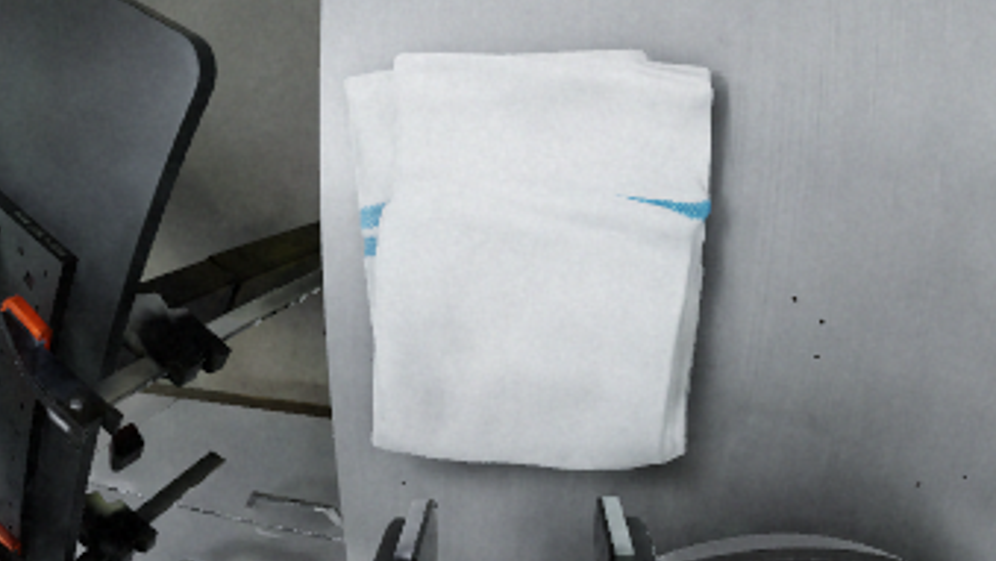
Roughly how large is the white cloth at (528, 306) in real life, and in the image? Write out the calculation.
Real size ≈ 18.3 cm
Endpoints: (528, 52), (528, 463)
Apparent size = 463 - 52 = 411 px
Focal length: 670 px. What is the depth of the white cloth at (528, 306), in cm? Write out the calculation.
Depth = focal length * real size / apparent size = 670 * 18.3 / 411 = 29.8 cm
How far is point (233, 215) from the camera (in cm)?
133.0
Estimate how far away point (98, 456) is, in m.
1.117
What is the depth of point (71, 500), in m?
0.385
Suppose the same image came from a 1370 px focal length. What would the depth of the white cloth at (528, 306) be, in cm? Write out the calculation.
Depth = focal length * real size / apparent size = 1370 * 18.3 / 411 = 61.0 cm
